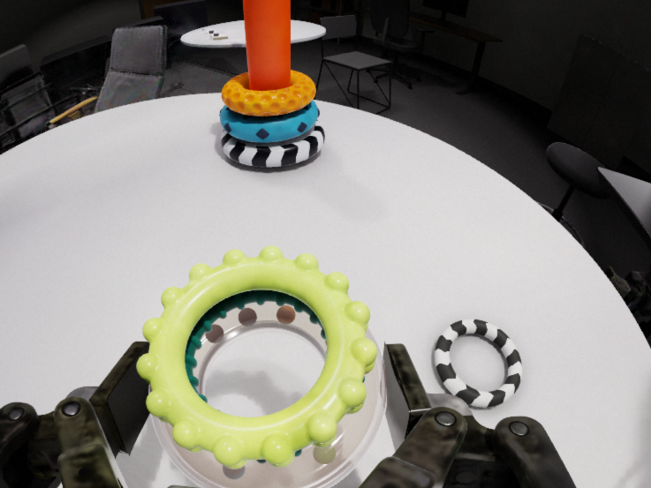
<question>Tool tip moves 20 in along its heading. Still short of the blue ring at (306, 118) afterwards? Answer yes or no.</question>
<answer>no</answer>
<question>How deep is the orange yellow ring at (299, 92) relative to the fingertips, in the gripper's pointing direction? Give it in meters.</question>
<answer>around 0.210 m</answer>
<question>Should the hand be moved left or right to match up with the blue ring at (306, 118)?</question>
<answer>right</answer>
